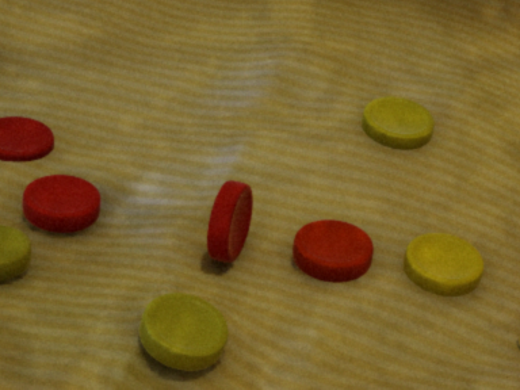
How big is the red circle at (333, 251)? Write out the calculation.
Physical size ≈ 3.2 cm
Edge pixels: (292, 251), (373, 251)
Size in the image = 373 − 292 = 81 px
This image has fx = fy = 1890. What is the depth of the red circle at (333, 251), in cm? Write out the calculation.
Depth = focal length × physical size / size in the image = 1890 × 3.2 / 81 = 74.7 cm
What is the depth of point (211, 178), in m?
0.79
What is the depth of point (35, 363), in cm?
67.6
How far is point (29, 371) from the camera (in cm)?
67.2
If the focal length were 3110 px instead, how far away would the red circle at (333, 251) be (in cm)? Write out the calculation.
Depth = focal length × physical size / size in the image = 3110 × 3.2 / 81 = 122.9 cm
